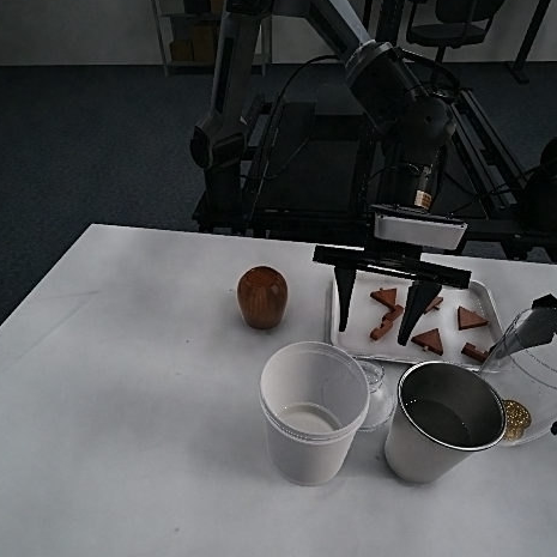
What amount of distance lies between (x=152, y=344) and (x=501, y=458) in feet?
1.521

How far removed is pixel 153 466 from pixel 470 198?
0.827 meters

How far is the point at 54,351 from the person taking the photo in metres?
0.524

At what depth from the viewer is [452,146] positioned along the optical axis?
106.6cm

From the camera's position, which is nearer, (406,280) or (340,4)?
(340,4)

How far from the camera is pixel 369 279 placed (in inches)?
25.07

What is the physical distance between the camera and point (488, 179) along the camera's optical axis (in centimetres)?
89.6

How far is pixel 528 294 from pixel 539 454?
0.902ft

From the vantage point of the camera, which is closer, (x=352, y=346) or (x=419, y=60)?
(x=419, y=60)

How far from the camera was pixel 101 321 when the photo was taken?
1.870 feet

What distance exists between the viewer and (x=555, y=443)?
1.451ft

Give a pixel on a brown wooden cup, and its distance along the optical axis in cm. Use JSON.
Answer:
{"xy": [258, 291], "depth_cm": 51.4}

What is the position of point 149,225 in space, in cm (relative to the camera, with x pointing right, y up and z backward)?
(-73.7, 29.0, -206.3)

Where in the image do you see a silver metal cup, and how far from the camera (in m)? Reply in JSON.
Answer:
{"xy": [454, 415], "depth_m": 0.394}

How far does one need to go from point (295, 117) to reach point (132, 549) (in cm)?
121.2

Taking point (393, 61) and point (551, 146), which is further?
point (551, 146)

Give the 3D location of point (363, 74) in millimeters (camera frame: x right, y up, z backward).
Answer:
(88, 215, -428)

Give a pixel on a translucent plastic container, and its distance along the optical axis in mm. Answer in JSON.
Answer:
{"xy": [319, 417], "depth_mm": 429}

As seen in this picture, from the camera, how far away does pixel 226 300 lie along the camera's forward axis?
60.9cm

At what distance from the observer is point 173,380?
0.492m
